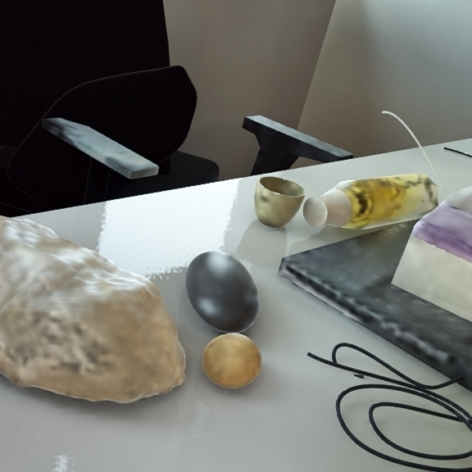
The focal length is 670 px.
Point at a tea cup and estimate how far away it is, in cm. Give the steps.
Pixel: (271, 203)
Edge pixels: (254, 195), (299, 210)
Size in pixels = √((299 - 254)² + (210 - 195)²) = 47 px
Actual size ≈ 5.1 cm
Depth = focal length × actual size / size in pixels = 670 × 5.1 / 47 = 72.7 cm
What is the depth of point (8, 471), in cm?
35.9
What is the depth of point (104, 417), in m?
0.411
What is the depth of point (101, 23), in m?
1.454
